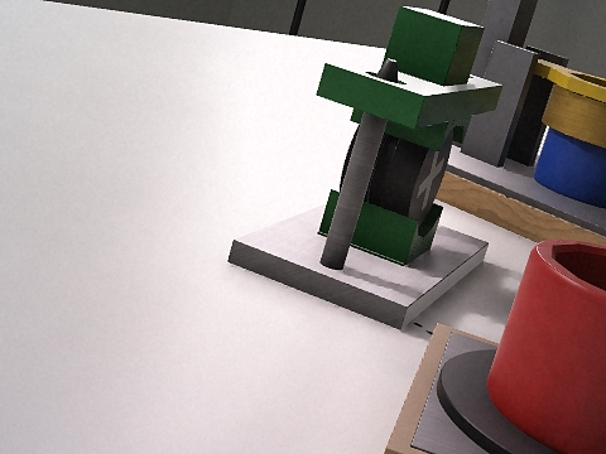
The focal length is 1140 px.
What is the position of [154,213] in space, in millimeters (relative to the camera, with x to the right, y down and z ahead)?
(-59, -5, 459)

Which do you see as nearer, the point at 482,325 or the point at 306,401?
the point at 306,401

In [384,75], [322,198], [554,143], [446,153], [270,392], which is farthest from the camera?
[554,143]

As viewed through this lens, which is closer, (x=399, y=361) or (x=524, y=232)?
(x=399, y=361)

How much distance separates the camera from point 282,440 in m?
0.297

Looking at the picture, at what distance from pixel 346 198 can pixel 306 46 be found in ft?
2.503

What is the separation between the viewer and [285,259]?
416mm

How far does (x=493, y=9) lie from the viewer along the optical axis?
0.671 meters

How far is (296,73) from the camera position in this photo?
947 millimetres

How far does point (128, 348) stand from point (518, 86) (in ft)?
1.257

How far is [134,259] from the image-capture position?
15.79 inches

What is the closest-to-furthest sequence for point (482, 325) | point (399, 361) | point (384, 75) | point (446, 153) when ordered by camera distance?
point (399, 361) → point (384, 75) → point (482, 325) → point (446, 153)

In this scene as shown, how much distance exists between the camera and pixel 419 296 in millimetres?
417

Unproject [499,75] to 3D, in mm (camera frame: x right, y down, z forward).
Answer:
(113, -88, 656)

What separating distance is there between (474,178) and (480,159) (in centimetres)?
5.1

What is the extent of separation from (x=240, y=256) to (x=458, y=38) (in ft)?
0.381

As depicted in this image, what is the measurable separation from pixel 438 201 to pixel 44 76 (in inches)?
9.26

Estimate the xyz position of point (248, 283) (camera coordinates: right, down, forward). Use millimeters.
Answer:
(-20, 20, 409)

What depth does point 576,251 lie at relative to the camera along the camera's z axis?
0.991ft

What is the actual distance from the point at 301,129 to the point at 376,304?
0.327 metres

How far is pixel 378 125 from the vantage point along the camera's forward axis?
406mm

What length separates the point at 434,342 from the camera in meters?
0.333

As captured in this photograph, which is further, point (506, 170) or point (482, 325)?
point (506, 170)
